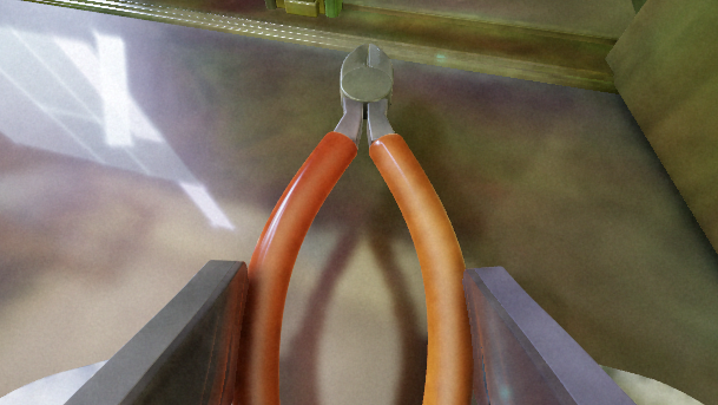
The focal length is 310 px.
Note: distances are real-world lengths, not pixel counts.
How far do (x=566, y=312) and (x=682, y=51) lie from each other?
110mm

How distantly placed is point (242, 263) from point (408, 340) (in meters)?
0.058

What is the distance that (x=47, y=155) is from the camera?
0.134m

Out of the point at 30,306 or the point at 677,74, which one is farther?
the point at 677,74

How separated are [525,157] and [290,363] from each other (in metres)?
0.119

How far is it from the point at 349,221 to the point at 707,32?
0.143 metres

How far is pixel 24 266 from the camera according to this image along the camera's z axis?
4.25 inches

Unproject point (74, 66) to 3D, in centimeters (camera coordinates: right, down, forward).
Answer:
(-15.3, -7.3, 16.6)

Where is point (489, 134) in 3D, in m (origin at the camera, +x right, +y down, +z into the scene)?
(0.058, -0.030, 0.139)

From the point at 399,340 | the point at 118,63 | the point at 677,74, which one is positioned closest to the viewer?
the point at 399,340

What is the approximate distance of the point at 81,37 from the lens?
181mm

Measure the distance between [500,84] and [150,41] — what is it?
0.194 meters

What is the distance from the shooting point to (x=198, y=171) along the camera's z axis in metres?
0.129

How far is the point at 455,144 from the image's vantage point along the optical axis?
5.35 inches

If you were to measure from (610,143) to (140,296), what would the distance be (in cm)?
19.2

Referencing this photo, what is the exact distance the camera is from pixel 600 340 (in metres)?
0.095

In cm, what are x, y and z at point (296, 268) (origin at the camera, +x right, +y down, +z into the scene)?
(-2.2, 2.3, 10.7)

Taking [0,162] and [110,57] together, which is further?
[110,57]

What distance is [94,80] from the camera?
0.160 metres

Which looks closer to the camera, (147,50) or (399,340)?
(399,340)

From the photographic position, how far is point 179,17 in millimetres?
185

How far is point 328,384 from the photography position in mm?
89

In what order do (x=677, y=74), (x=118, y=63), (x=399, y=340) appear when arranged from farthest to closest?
(x=118, y=63) > (x=677, y=74) > (x=399, y=340)
